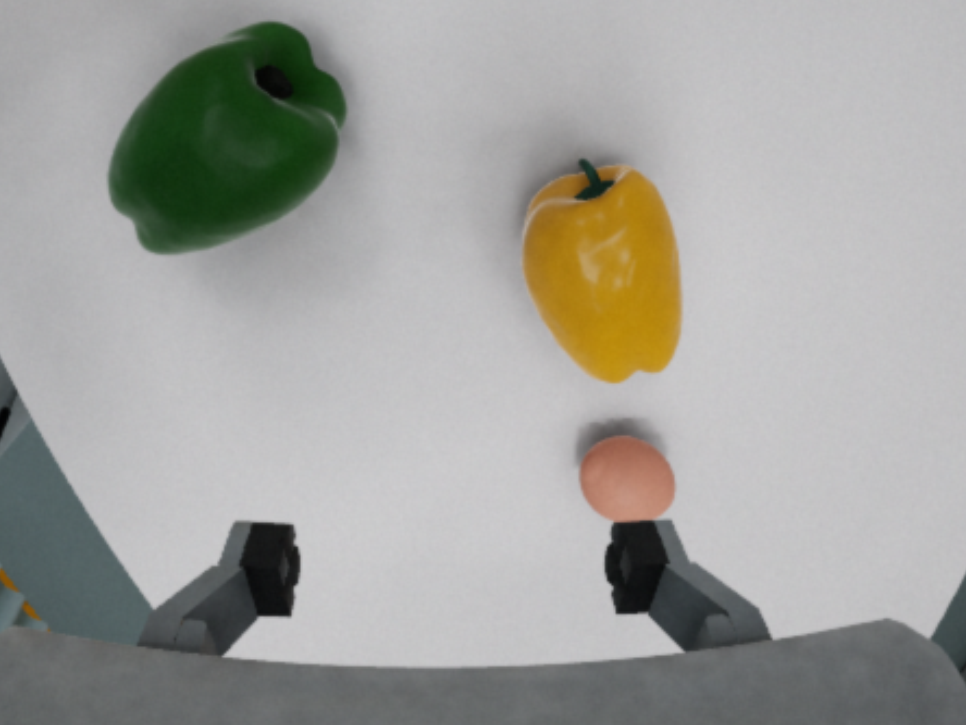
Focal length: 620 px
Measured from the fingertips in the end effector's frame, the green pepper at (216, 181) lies 8.3 cm left, 6.9 cm up and 10.3 cm forward.
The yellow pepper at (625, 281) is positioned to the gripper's right.
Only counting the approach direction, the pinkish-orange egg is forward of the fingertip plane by 14.9 cm.
